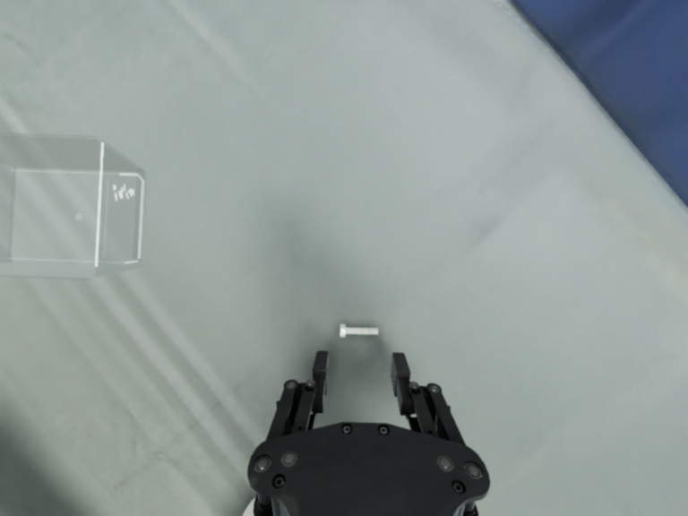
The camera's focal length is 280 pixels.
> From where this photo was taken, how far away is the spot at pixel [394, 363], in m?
0.164
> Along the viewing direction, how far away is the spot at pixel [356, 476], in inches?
4.0
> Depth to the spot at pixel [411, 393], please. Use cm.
14.1
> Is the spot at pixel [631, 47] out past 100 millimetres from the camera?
Yes.
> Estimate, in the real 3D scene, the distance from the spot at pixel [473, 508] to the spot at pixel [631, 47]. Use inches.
12.0
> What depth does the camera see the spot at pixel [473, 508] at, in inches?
4.2
